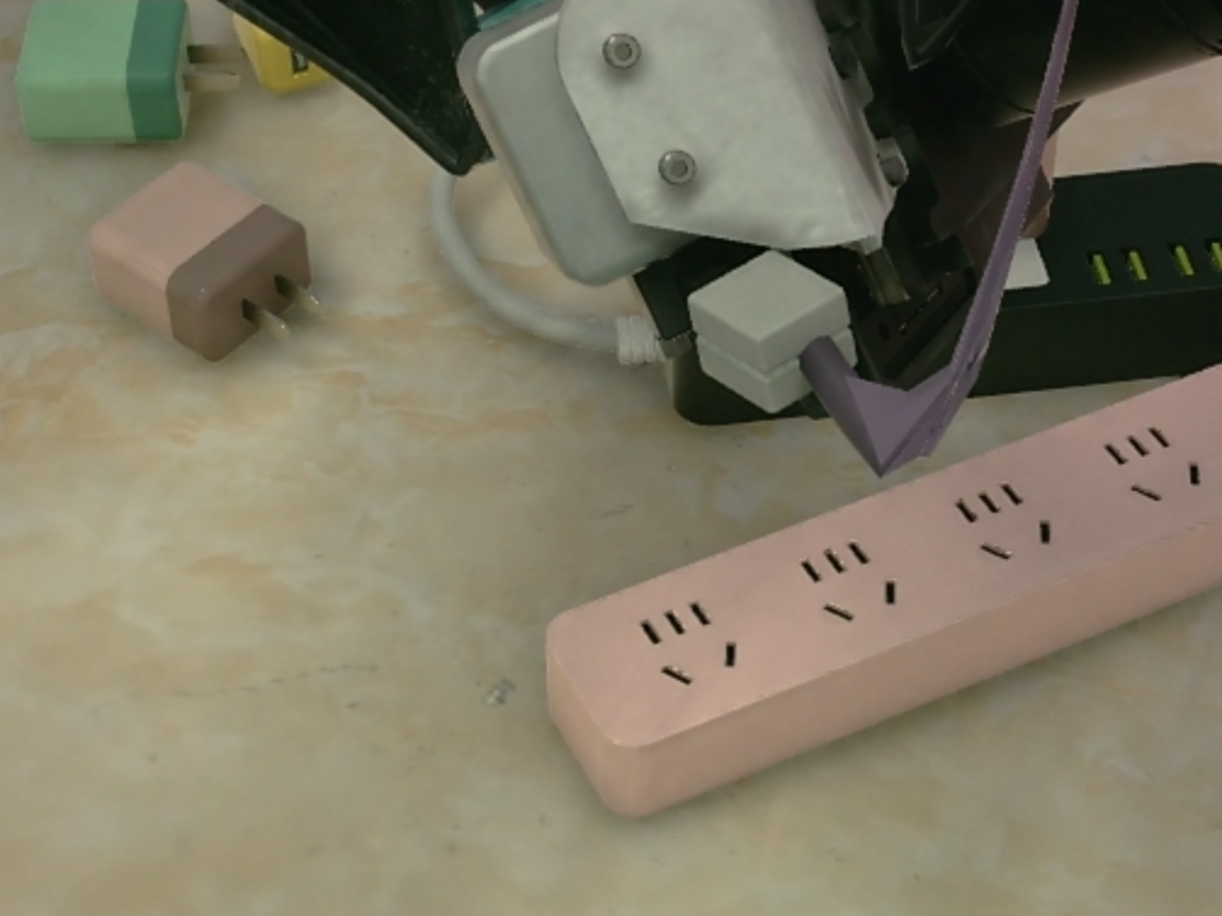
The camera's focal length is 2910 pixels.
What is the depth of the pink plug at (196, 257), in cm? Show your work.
Physical size ≈ 5.3 cm
Endpoints: (116, 209), (285, 310)
Size in the image = √((285 - 116)² + (310 - 209)²) = 197 px
Distance from the camera = focal length × physical size / size in the image = 2910 × 5.3 / 197 = 78.3 cm
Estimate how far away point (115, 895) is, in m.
0.657
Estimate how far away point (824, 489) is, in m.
0.740
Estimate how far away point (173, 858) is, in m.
0.664
